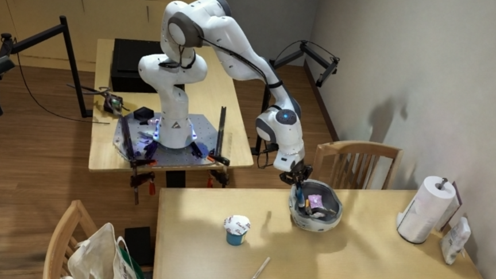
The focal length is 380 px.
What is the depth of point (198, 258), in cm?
137.6
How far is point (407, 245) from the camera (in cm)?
162.5
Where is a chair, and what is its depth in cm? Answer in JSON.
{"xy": [379, 148], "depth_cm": 196.5}
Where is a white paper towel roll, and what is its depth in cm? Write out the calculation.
Position in the image: (429, 207)
Opposite edges: (412, 200), (439, 218)
Span in pixels = sqrt((439 - 412)^2 + (218 - 200)^2) = 32 px
Real span: about 13.1 cm
Distance = focal length * real span / span in pixels = 380 * 13.1 / 32 = 155.6 cm
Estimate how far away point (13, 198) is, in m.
2.33
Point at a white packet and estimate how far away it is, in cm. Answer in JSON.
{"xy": [459, 233], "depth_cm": 151.4}
